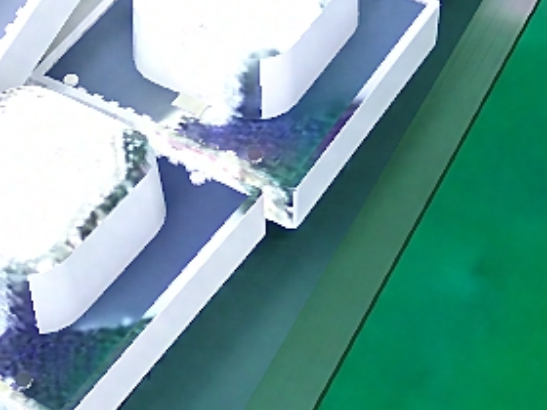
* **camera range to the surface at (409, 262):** 42.7 centimetres.
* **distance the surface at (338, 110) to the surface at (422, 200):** 4.8 centimetres.
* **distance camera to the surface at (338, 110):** 40.6 centimetres.
